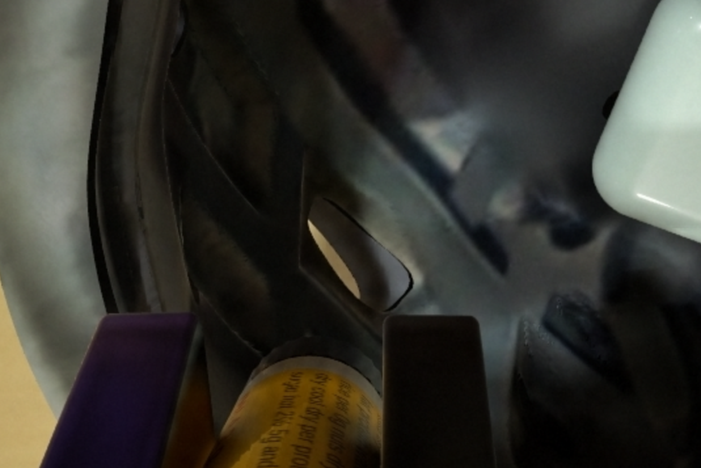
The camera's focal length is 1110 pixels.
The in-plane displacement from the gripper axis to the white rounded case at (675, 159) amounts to 0.065 metres to the right and 0.036 metres down.
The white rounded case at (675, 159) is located 0.150 metres from the end effector's fingertips.
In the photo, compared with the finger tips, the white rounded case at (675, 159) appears higher.
